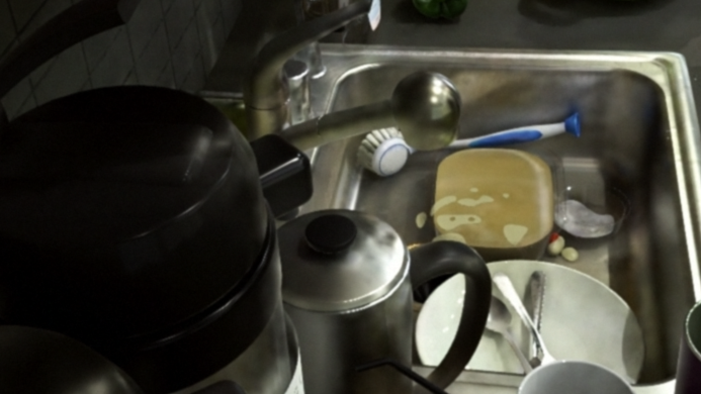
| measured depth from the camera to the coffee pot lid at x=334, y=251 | 64 cm |
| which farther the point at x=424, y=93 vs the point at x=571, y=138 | The point at x=571, y=138 |
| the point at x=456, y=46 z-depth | 127 cm |
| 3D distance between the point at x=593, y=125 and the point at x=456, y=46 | 19 cm |
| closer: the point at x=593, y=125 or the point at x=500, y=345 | The point at x=500, y=345 |
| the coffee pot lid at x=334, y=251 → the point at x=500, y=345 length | 46 cm |
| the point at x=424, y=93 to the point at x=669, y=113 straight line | 40 cm |
